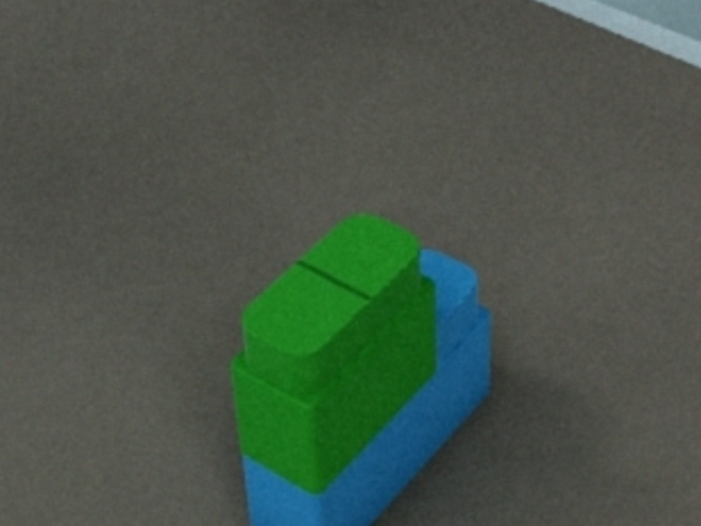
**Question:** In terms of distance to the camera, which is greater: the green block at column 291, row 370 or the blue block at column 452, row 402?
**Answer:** The blue block is the more distant one.

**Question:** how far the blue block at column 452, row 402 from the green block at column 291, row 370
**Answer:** It comes to 9.8 cm.

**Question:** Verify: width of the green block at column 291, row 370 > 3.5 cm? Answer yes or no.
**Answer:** Yes

